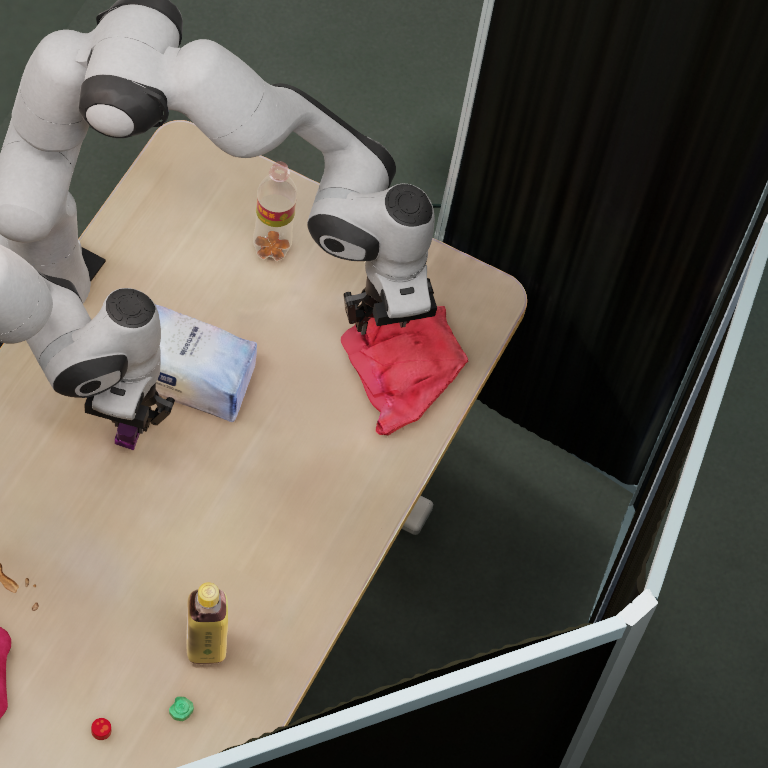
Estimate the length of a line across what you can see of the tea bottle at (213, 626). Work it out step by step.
Actual size ~ 5.8 cm
Opposite edges: (187, 626), (228, 626)
Apparent size = 228 - 187 = 41 px
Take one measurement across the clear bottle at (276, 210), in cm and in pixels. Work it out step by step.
Actual size ~ 6.2 cm
Opposite edges: (256, 209), (294, 212)
Apparent size = sqrt((294 - 256)**2 + (212 - 209)**2) = 38 px
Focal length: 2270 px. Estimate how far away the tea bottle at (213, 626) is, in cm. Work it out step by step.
Distance from the camera = focal length * actual size / apparent size = 2270 * 5.8 / 41 = 321.1 cm
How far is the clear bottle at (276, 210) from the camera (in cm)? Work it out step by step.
Distance from the camera = focal length * actual size / apparent size = 2270 * 6.2 / 38 = 370.4 cm
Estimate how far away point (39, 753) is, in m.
3.25
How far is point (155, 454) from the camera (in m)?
3.51
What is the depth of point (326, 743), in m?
2.24
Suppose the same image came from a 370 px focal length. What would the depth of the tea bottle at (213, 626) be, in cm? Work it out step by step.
Distance from the camera = focal length * actual size / apparent size = 370 * 5.8 / 41 = 52.3 cm
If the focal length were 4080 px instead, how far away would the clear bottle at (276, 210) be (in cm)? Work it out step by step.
Distance from the camera = focal length * actual size / apparent size = 4080 * 6.2 / 38 = 665.7 cm
